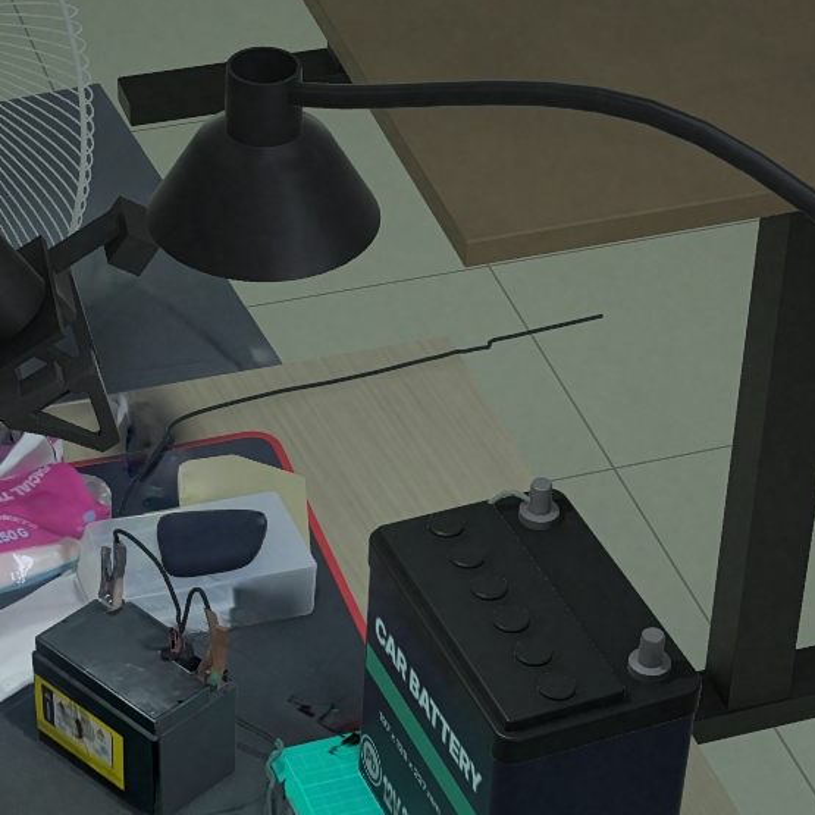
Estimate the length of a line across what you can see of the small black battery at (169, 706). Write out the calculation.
True size ≈ 13.7 cm
Edge pixels: (56, 622), (234, 754)
Apparent size = √((234 − 56)² + (754 − 622)²) = 222 px
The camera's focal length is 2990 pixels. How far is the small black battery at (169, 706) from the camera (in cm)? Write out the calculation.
Depth = focal length × true size / apparent size = 2990 × 13.7 / 222 = 184.5 cm
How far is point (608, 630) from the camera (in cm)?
170.9
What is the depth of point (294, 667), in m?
1.948
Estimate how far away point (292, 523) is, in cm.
199.4
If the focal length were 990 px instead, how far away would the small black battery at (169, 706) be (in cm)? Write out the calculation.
Depth = focal length × true size / apparent size = 990 × 13.7 / 222 = 61.1 cm
